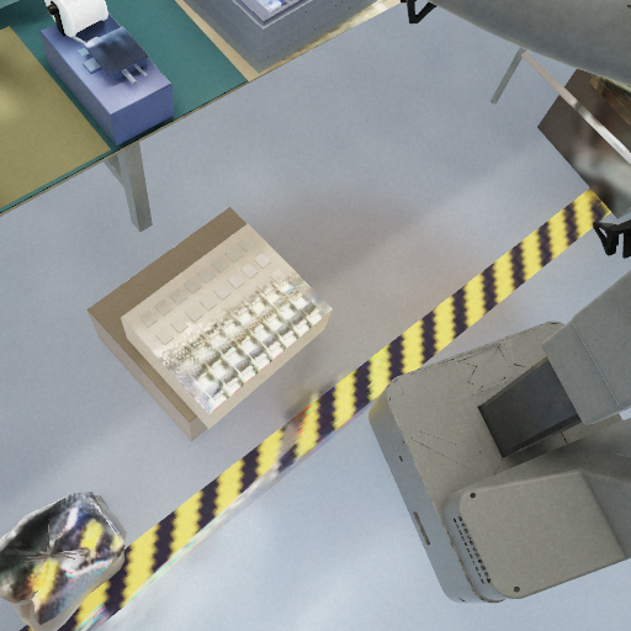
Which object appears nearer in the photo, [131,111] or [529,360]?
[131,111]

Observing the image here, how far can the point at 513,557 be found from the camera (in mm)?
1257

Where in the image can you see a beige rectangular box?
[132, 329]

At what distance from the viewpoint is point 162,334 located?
1.400m

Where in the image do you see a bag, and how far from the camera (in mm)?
[44, 566], 1352 mm

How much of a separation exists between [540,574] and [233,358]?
71.6cm

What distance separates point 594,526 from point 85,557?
3.240 ft

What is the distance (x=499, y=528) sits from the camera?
1.275m

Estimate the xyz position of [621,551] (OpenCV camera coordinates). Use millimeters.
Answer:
(537, 414, 1190)

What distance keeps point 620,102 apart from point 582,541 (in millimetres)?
1216

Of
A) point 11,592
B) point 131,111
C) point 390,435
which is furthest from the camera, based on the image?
point 390,435

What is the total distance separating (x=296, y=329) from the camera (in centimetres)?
145.3

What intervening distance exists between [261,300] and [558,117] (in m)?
1.204

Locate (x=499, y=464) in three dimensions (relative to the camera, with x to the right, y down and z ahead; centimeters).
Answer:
(39.8, 32.1, 146.5)

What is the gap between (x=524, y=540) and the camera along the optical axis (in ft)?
4.117

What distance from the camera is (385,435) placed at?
1569 mm

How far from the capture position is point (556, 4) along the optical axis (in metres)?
0.412

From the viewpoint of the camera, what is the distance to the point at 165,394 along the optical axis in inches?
58.45

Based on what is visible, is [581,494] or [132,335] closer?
[581,494]
